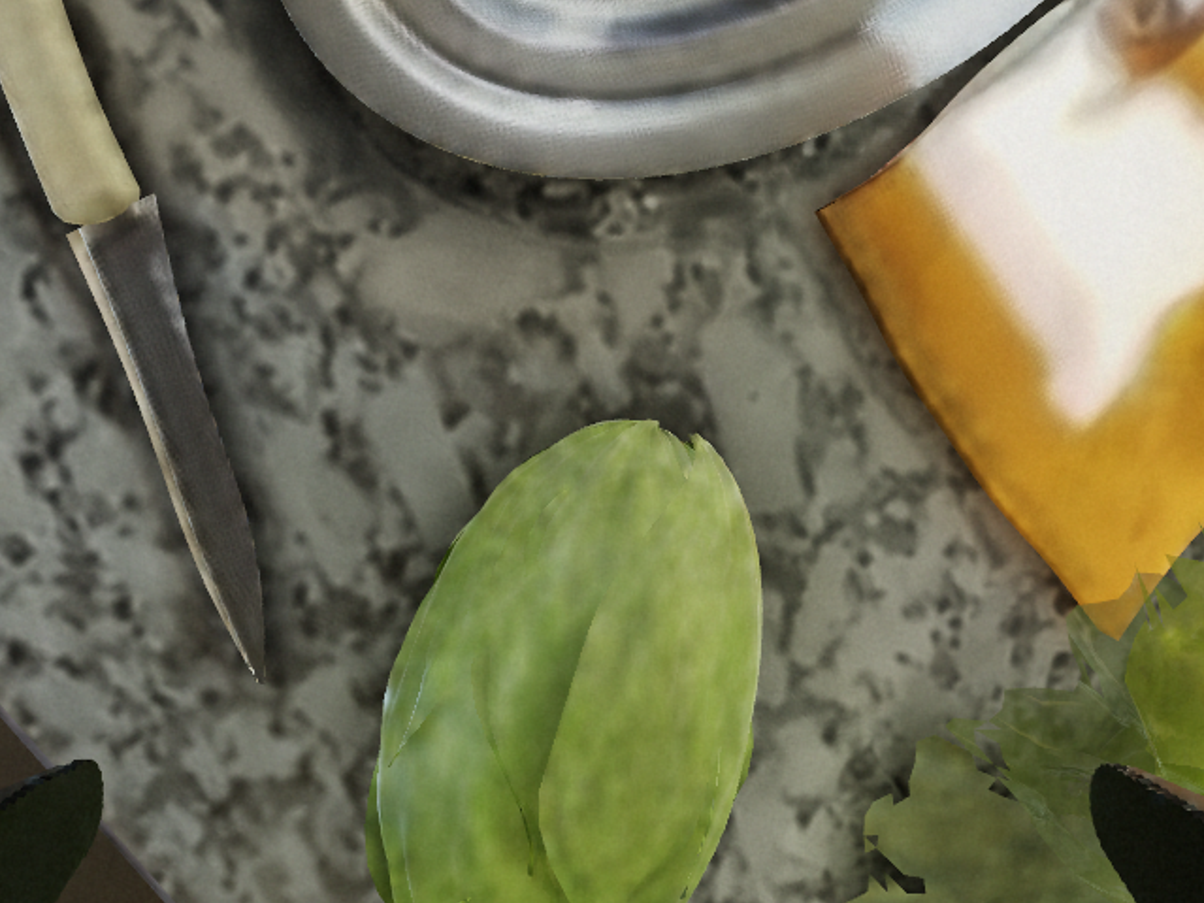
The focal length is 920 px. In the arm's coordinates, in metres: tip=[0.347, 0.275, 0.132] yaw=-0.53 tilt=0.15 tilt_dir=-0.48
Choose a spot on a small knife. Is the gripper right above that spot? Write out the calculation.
Small knife: at (176, 410)
Where the gripper would land: (539, 541)
Gap right in the image ≈ -0.070 m
Gap up in the image ≈ 0.019 m
Image right, in the arm's axes = (cos(yaw), sin(yaw)) = (cos(-0.53), sin(-0.53)) = (0.863, -0.506)
Image up, in the arm's axes = (-sin(yaw), cos(yaw)) = (0.506, 0.863)
Move = gap right * image right + gap up * image up = -0.070 * (0.863, -0.506) + 0.019 * (0.506, 0.863) = (-0.051, 0.052) m
Target = tip + move = (0.347, 0.275) + (-0.051, 0.052) = (0.296, 0.327) m
Length of the move = sqrt((-0.051)^2 + 0.052^2) = 0.073 m
Lined up (within 0.02 m)? 0.073 >= 0.02, so no
